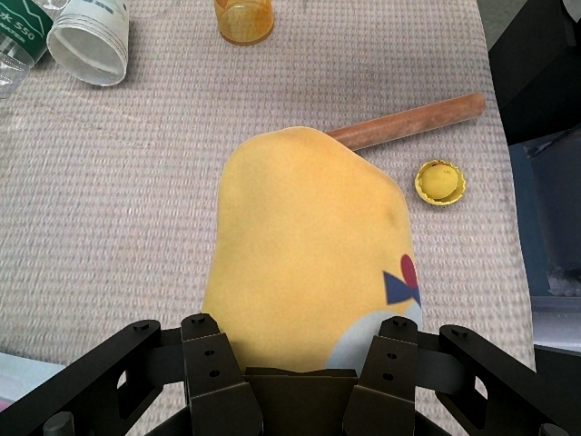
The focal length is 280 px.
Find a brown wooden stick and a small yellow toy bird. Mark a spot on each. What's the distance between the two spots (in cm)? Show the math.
Brown wooden stick: at (477, 102), depth: about 29.8 cm
Small yellow toy bird: at (431, 184), depth: about 27.3 cm
Gap across the image: about 10.8 cm
Depth gap = 29.8 - 27.3 = 2.5 cm
Distance = sqrt(gap across the image^2 + depth gap^2) = sqrt(10.8^2 + 2.5^2) = 11.1 cm
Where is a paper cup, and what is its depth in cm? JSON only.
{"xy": [81, 59], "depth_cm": 33.7}
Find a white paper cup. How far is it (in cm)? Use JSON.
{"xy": [99, 12], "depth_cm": 30.3}
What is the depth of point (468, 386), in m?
0.093
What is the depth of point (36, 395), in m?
0.068
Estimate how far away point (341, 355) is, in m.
0.094
